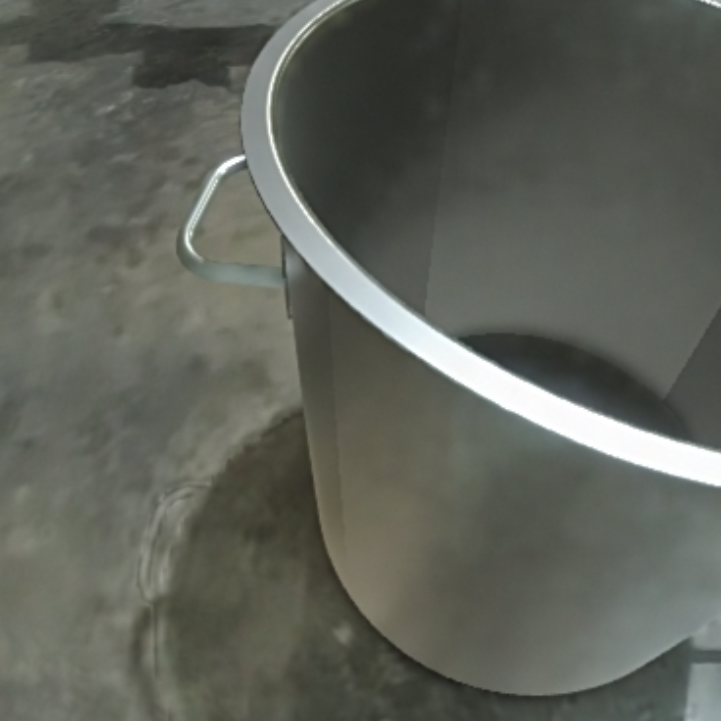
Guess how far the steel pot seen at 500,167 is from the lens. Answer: Approximately 544 millimeters.
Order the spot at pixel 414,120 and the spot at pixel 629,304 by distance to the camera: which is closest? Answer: The spot at pixel 414,120, it seems.
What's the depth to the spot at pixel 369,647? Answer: Approximately 526 millimeters.
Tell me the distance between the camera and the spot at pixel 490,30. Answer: 436 millimeters.
